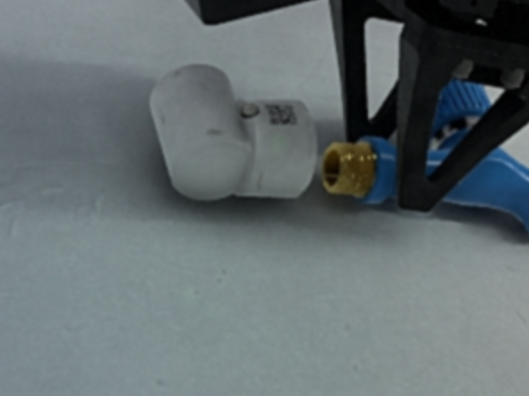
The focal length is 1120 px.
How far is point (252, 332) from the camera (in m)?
0.389
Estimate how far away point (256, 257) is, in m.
0.423
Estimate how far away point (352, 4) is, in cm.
46.1
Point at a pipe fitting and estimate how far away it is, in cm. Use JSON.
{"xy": [247, 159], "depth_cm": 42.5}
